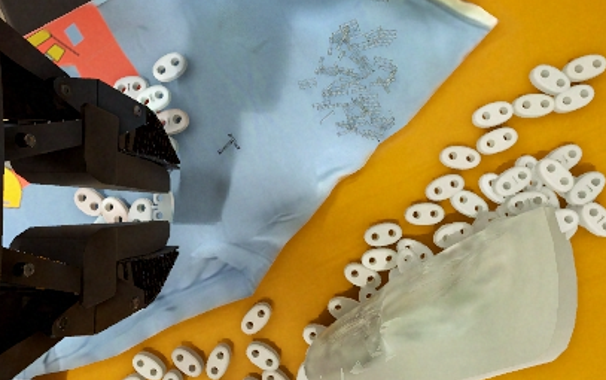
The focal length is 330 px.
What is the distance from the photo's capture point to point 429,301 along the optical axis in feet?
0.538

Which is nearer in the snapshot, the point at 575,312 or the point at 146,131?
the point at 146,131

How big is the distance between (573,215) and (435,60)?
118 millimetres

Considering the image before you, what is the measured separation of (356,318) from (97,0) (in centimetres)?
26.4

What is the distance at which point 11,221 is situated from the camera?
0.724 ft

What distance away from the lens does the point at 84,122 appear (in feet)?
0.359

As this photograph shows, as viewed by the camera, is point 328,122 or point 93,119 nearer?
point 93,119

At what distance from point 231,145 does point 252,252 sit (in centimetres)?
7.0

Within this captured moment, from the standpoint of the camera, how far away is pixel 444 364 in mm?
163

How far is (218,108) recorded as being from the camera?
217 millimetres

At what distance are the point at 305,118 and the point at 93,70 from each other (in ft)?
0.482

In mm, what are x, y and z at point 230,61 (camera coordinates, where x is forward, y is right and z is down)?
(218, -48, -82)

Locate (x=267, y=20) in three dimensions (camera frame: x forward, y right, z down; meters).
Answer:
(0.219, -0.023, -0.108)

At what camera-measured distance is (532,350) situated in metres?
0.177

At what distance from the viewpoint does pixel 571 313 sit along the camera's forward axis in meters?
0.191

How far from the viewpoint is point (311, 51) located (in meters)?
0.216

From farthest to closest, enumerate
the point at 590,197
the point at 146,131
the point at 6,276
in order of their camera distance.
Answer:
the point at 590,197 → the point at 146,131 → the point at 6,276
